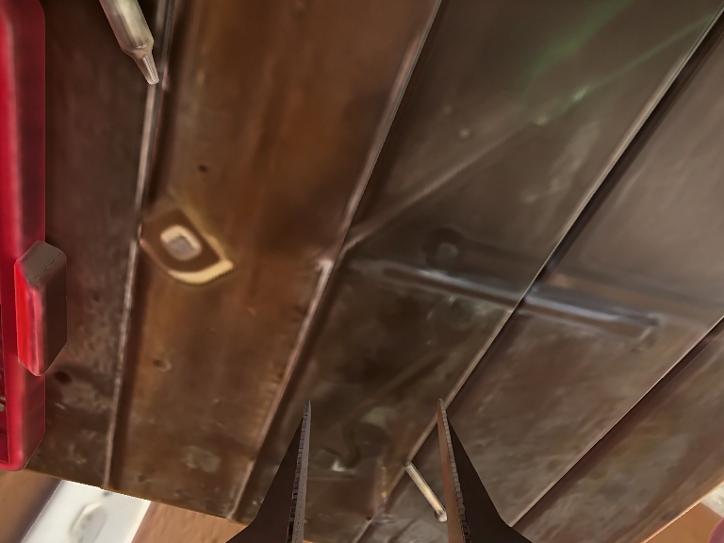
Q: i need the depth for point <348, 433>
I need it in cm. Roughly is fine.
A: Maybe 29 centimeters.
Q: I'd like the distance from the camera to the long metal bolt at <437, 504>. I need it in cm. Roughly is fine.
A: About 31 centimeters from the camera.
Q: Guess how far point <44, 67> is from the lens. I need it in cm. Roughly is fine.
A: It's 18 centimeters away.
Q: How much farther than point <38, 124> is point <494, 374> from the camera (cm)? Roughly is fine.
A: By about 7 centimeters.
Q: What's the as-the-crow-flies distance from the long metal bolt at <437, 504> to point <494, 374> (cm)? Roughly is fine.
A: Estimated: 10 centimeters.
